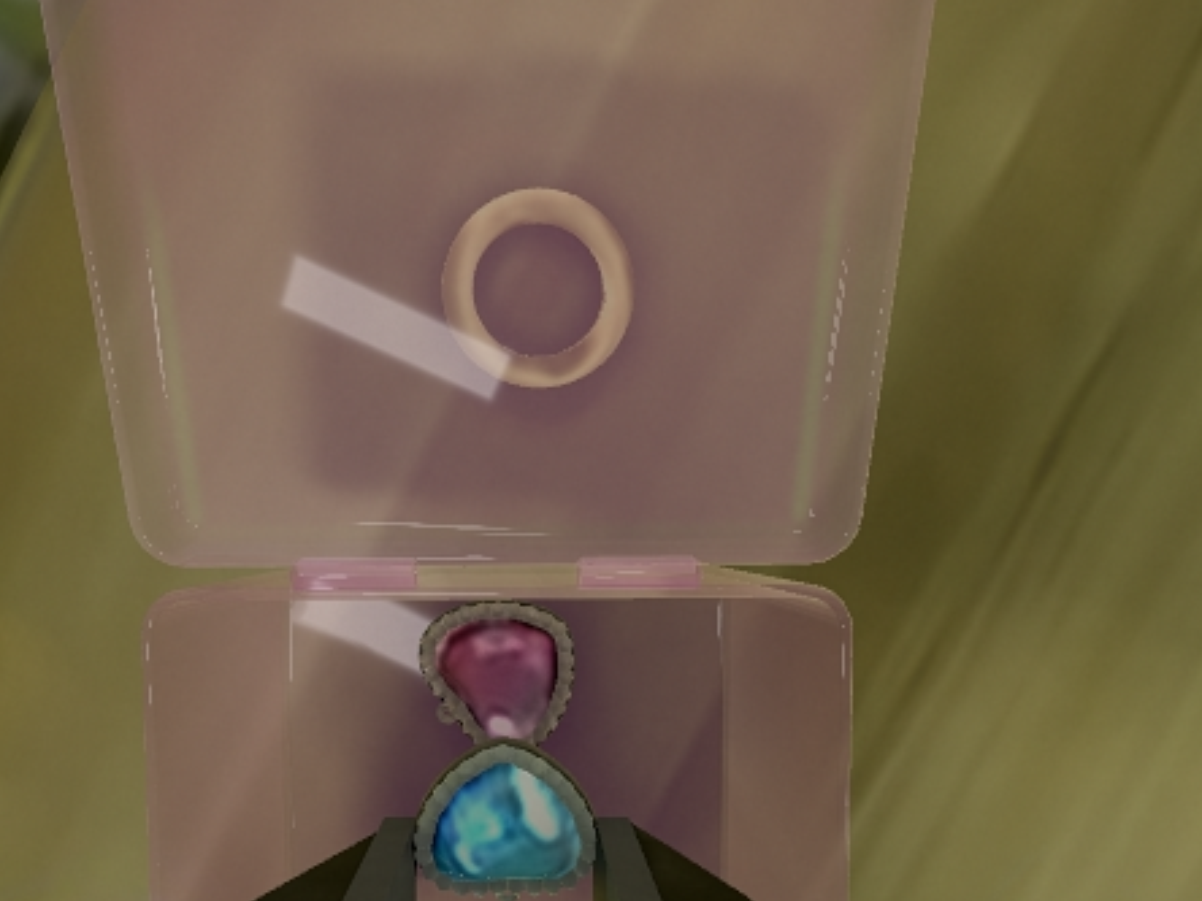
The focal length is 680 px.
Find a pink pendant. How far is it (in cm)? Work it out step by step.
Pixel: (496, 666)
Edge pixels: (422, 672), (573, 672)
Size in pixels = 573 - 422 = 151 px
Actual size: about 3.1 cm
Distance = focal length * actual size / size in pixels = 680 * 3.1 / 151 = 14.0 cm
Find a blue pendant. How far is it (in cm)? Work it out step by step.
Pixel: (531, 807)
Edge pixels: (420, 804), (595, 835)
Size in pixels = sqrt((595 - 420)^2 + (835 - 804)^2) = 178 px
Actual size: about 3.2 cm
Distance = focal length * actual size / size in pixels = 680 * 3.2 / 178 = 12.2 cm
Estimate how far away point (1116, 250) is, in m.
0.143
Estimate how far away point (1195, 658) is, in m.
0.147
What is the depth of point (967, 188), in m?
0.142
